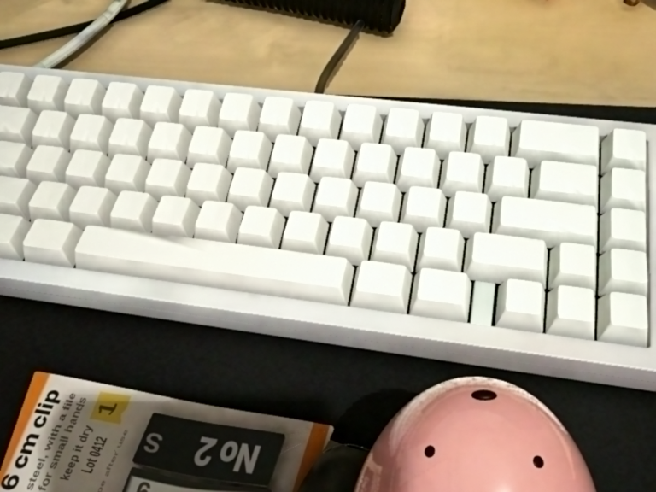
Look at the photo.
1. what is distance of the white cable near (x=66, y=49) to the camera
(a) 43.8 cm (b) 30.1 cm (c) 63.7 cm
(a) 43.8 cm
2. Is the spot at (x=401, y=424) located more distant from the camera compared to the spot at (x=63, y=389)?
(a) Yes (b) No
(b) No
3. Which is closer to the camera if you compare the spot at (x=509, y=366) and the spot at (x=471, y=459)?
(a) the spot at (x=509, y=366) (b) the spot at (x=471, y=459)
(b) the spot at (x=471, y=459)
